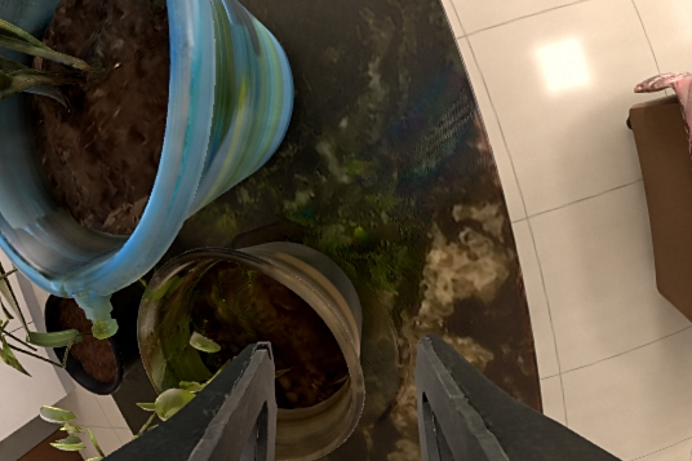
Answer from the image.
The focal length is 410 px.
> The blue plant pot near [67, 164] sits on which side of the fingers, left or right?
To grasp the blue plant pot near [67, 164], the jaws have to slide left.
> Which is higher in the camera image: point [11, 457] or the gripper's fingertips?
The gripper's fingertips are higher in the camera image.
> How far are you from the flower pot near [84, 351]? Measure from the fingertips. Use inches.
The flower pot near [84, 351] is located 9.4 inches from the end effector's fingertips.
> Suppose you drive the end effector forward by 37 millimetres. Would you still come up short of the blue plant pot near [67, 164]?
yes
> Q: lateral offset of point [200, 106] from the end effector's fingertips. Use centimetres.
To line the gripper up with point [200, 106], it needs to move 3.4 centimetres left.
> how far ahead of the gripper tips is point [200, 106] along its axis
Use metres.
The fingertips would come level with point [200, 106] after a forward move of 0.026 metres.
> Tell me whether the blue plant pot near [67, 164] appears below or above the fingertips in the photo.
The blue plant pot near [67, 164] appears above the fingertips in the photo.
